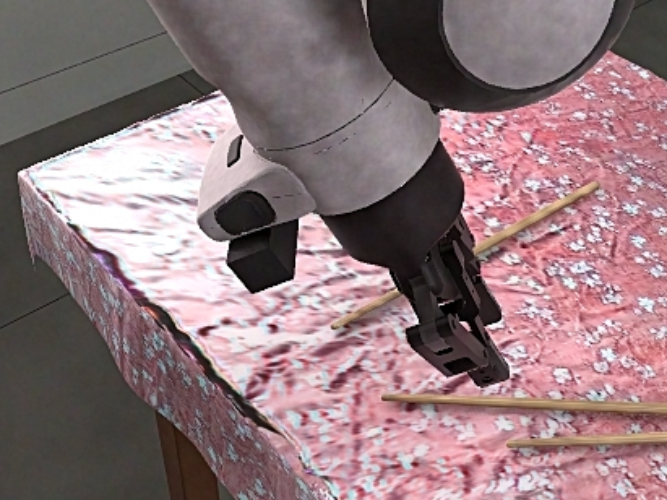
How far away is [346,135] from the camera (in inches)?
17.07

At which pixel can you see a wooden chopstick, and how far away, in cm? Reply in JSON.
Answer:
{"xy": [500, 401], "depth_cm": 60.8}

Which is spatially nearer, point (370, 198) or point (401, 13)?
point (401, 13)

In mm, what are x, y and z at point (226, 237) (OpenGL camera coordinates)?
(-54, 6, -494)

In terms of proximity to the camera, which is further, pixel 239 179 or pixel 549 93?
pixel 239 179

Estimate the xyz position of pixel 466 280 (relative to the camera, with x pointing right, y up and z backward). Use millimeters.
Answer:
(73, -16, -527)

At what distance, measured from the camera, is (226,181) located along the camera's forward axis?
483mm

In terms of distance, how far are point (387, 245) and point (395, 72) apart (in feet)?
0.490

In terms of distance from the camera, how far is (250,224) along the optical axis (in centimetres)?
48.6

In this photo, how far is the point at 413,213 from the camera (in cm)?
47.6

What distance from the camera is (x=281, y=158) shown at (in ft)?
1.471

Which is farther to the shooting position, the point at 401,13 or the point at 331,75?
the point at 331,75

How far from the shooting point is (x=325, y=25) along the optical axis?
0.404 metres

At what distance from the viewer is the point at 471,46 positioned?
322 mm

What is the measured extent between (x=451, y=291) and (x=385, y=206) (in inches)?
3.04

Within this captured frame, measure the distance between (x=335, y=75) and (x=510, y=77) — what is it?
10.9cm

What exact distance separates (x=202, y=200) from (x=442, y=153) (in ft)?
0.407

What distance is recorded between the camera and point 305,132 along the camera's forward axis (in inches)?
16.97
